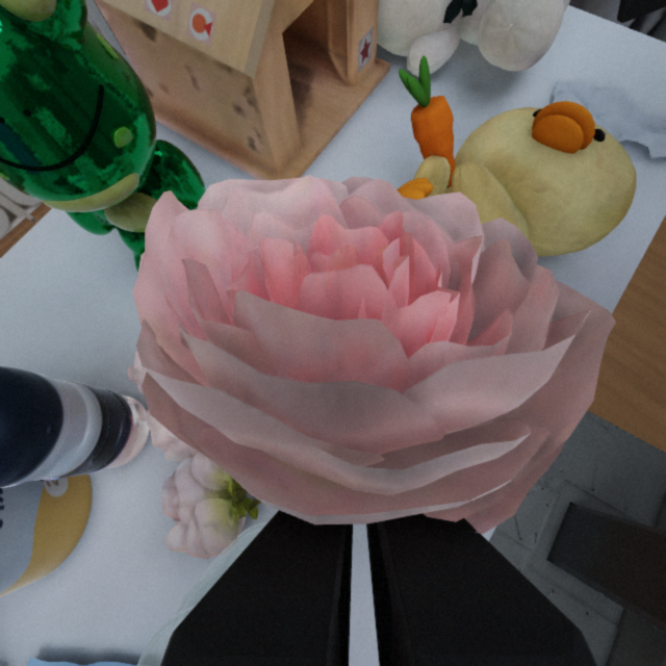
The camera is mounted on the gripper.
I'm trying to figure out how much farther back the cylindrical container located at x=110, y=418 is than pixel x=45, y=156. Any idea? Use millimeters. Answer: 84 millimetres
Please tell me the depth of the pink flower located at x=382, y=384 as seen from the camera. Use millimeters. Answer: 56 millimetres
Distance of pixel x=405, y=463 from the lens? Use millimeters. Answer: 68 millimetres
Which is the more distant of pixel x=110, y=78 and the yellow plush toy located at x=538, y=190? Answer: the yellow plush toy located at x=538, y=190
